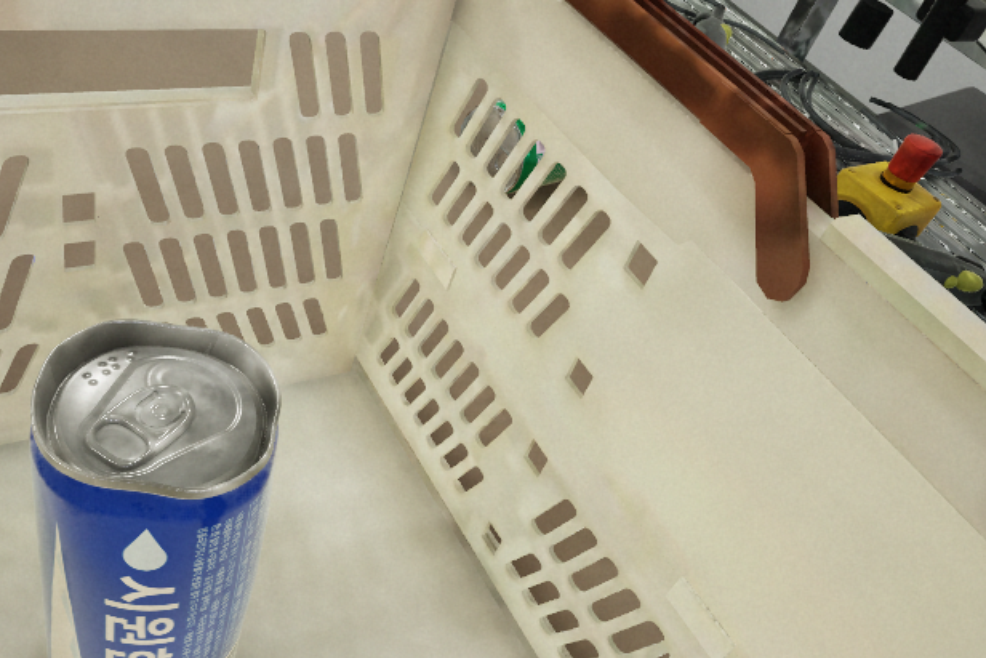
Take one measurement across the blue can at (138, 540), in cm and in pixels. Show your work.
Actual size ~ 4.9 cm
Edges: (37, 531), (260, 551)
Size in the image = sqrt((260 - 37)**2 + (551 - 531)**2) = 224 px
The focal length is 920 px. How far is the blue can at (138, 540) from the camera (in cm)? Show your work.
Distance from the camera = focal length * actual size / size in the image = 920 * 4.9 / 224 = 20.1 cm
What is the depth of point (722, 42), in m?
1.028
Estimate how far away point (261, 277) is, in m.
0.330
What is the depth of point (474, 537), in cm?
33.7
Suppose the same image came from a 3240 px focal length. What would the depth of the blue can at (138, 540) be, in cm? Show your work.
Distance from the camera = focal length * actual size / size in the image = 3240 * 4.9 / 224 = 70.9 cm
